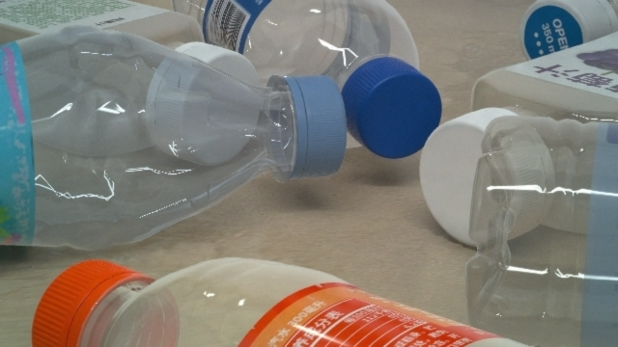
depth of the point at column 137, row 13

22.7 in.

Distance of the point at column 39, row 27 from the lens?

22.0 in.

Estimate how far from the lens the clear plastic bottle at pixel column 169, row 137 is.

18.0 in.

